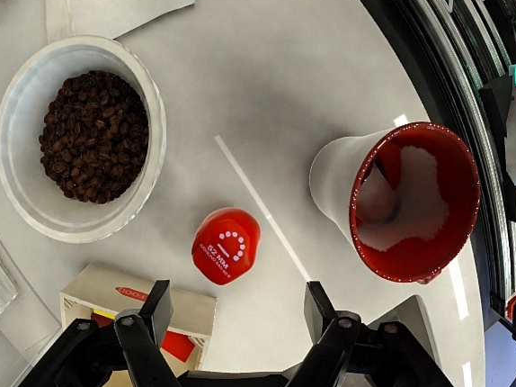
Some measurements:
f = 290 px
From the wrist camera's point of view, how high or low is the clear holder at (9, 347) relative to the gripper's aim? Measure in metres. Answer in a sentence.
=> In the tool frame, the up-or-down offset from the tool line to the clear holder at (9, 347) is 0.093 m down.
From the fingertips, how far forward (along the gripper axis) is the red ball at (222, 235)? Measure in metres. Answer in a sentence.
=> The fingertips would come level with the red ball at (222, 235) after a forward move of 0.050 m.
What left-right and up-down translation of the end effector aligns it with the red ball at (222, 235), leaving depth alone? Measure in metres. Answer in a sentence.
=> The gripper is lined up with the red ball at (222, 235) once it moves 0.011 m to the left and 0.016 m up.
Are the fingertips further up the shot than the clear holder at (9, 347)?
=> Yes.
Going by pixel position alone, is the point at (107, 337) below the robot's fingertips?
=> Yes.
